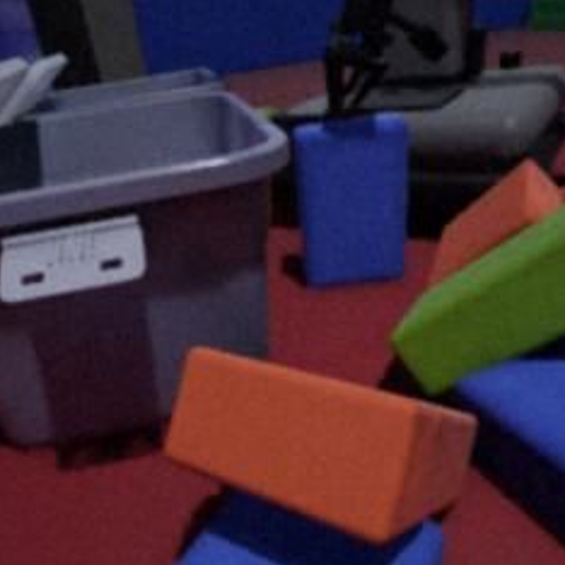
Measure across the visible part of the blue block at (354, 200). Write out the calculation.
Real span ≈ 15.0 cm
Endpoints: (299, 205), (407, 196)
Apparent span = √((407 - 299)² + (205 - 196)²) = 108 px
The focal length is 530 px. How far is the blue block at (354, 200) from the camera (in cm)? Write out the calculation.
Depth = focal length · real span / apparent span = 530 · 15.0 / 108 = 73.6 cm
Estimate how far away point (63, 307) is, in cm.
47.4
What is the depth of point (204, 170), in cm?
40.3
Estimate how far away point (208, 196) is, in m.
0.431
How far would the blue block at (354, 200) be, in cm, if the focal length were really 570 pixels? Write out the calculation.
Depth = focal length · real span / apparent span = 570 · 15.0 / 108 = 79.2 cm
